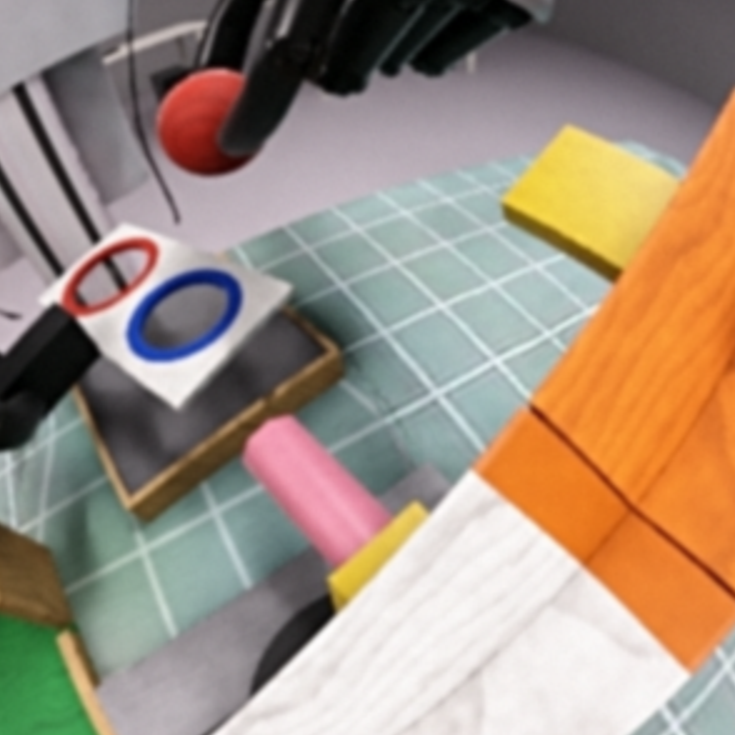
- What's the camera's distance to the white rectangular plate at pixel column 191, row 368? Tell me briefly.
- Roughly 15 cm.
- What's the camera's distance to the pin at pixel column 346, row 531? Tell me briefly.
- Roughly 10 cm.
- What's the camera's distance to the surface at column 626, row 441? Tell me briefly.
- Roughly 7 cm.
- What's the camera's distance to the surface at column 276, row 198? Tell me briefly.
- Roughly 174 cm.
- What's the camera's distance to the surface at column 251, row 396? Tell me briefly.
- Roughly 20 cm.
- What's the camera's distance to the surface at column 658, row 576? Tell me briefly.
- Roughly 6 cm.
